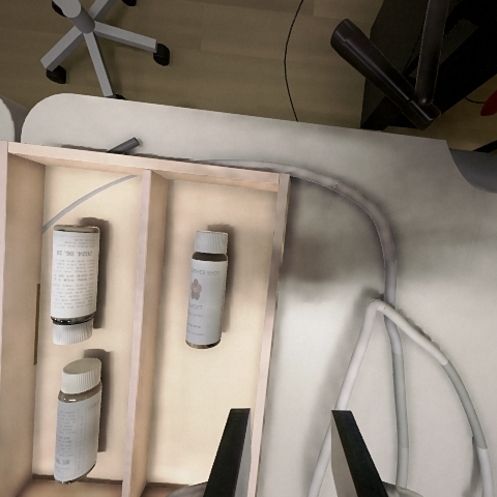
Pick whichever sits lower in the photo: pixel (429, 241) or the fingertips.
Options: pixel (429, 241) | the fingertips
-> the fingertips
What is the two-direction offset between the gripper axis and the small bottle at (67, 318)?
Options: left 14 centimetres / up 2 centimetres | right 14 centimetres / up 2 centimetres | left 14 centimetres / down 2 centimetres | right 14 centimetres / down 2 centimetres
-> left 14 centimetres / up 2 centimetres
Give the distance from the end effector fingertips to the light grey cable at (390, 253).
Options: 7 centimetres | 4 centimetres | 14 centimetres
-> 14 centimetres
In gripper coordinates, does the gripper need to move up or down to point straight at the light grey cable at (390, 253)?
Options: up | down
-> up
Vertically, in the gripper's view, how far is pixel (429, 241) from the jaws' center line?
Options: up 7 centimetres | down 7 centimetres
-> up 7 centimetres
